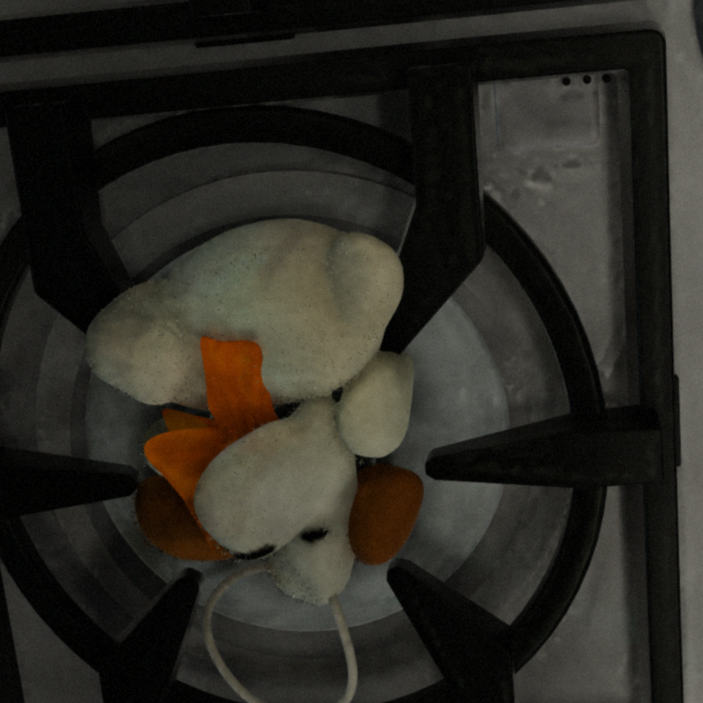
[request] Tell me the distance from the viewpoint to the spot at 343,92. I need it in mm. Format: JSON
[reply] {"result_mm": 214}
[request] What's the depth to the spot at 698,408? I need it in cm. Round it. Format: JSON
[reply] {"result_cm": 23}
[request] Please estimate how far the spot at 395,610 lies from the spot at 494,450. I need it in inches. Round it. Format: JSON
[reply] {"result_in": 2}
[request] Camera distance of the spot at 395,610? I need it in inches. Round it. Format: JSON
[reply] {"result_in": 10}
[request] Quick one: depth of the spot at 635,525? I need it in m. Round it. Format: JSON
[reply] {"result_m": 0.24}
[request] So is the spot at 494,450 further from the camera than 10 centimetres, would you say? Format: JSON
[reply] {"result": true}
